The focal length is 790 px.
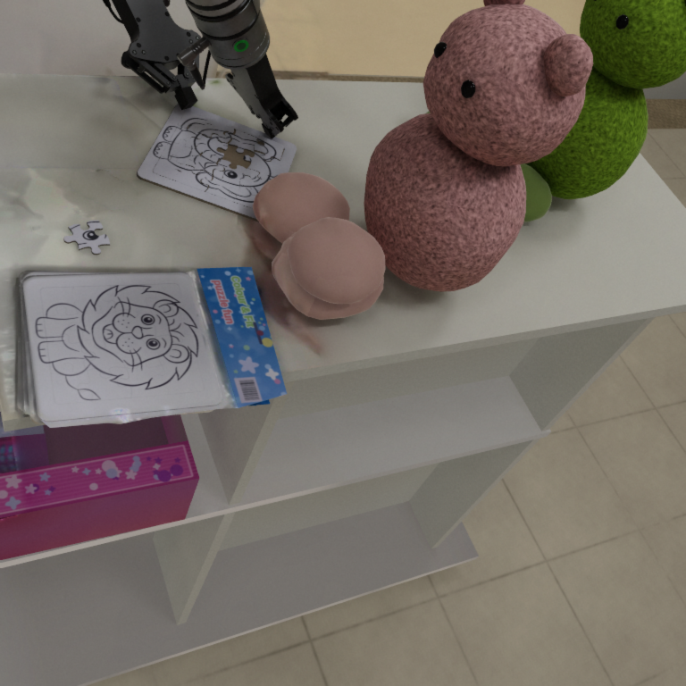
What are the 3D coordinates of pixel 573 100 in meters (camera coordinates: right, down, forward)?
(0.176, -0.185, 0.606)

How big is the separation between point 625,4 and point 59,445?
812 mm

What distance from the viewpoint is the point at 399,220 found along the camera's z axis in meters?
0.696

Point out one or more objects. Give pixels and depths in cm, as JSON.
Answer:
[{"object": "wrapped puzzle", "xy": [144, 359], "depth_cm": 62.2}, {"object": "white eye jigsaw tile", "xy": [81, 236], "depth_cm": 69.5}, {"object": "pink toy", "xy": [465, 146], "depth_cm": 64.1}]

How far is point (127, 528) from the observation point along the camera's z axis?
0.989 m

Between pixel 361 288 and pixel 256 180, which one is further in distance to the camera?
pixel 256 180

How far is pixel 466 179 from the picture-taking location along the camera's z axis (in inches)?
26.31

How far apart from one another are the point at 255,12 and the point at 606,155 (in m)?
0.406

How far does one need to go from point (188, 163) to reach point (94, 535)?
0.476 metres

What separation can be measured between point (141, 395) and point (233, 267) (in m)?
0.165

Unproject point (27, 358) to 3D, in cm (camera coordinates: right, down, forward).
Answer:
(-23.7, 1.2, 59.5)

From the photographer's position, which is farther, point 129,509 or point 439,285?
point 129,509

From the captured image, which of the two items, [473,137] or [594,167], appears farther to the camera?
[594,167]

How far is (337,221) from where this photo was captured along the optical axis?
67.4 centimetres

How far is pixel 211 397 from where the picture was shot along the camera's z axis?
0.619 meters

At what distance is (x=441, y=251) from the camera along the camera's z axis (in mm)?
686

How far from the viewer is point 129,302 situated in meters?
0.651

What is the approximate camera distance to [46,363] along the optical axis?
0.594m
